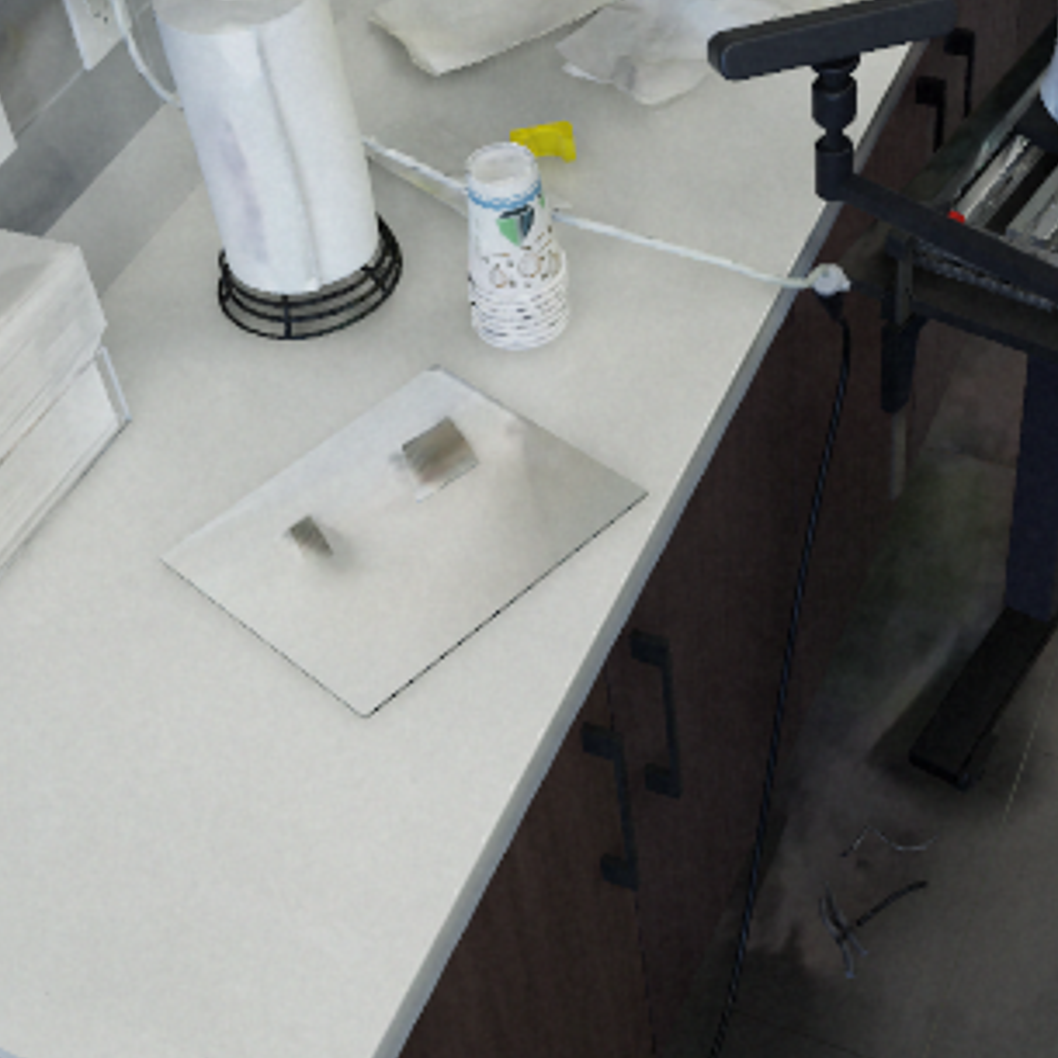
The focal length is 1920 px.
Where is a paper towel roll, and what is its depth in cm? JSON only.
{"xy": [265, 53], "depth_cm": 153.9}
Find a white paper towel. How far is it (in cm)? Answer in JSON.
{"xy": [445, 22], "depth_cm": 207.0}
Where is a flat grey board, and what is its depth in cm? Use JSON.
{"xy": [414, 494], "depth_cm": 158.0}
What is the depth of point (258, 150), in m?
1.595
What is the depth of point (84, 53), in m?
1.703
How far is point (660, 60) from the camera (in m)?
1.971
